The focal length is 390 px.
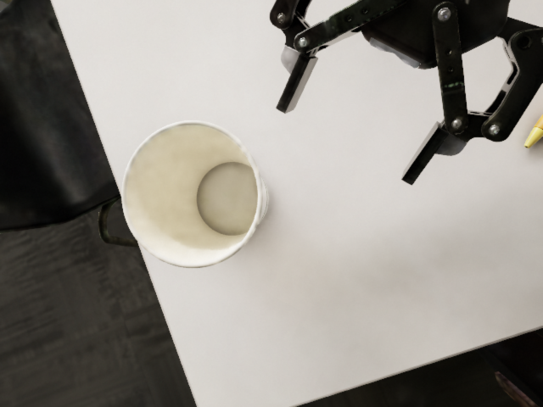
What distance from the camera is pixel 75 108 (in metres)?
0.705

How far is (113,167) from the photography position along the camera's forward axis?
0.361 m

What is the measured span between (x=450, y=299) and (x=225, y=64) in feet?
0.897

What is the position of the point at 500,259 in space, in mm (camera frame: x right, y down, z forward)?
(180, 44, 308)

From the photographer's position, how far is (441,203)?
0.316 m

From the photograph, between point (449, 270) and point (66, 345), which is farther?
point (66, 345)

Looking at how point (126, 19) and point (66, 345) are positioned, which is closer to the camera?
point (126, 19)

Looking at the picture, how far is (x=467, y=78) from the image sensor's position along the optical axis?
31.4cm

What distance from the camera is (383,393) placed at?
3.345 feet

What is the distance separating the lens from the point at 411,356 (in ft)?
1.042

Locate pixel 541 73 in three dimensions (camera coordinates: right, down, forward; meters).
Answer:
(0.135, -0.065, 0.196)

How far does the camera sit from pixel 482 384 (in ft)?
3.225

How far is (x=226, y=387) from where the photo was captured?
341 millimetres

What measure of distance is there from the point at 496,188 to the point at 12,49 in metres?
0.788

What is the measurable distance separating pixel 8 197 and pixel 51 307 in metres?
0.759

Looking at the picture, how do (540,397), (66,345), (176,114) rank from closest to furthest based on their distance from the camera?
(176,114), (540,397), (66,345)

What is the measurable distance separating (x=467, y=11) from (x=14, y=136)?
0.672m
